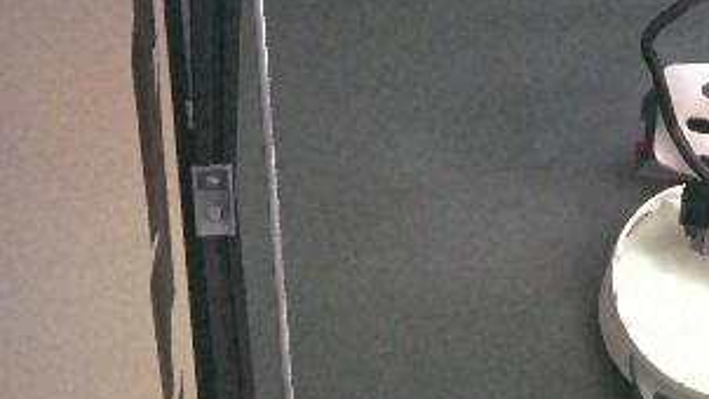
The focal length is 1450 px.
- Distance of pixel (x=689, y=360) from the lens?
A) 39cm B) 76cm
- B
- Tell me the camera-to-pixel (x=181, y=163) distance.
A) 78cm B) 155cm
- A
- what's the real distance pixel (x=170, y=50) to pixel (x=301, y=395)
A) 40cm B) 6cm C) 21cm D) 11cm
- C
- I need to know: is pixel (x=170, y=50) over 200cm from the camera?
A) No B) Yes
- A
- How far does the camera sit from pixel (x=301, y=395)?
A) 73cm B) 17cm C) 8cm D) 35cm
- A
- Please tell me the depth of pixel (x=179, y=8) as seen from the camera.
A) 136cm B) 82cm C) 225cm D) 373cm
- B
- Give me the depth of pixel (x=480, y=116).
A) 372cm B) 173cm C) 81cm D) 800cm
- C
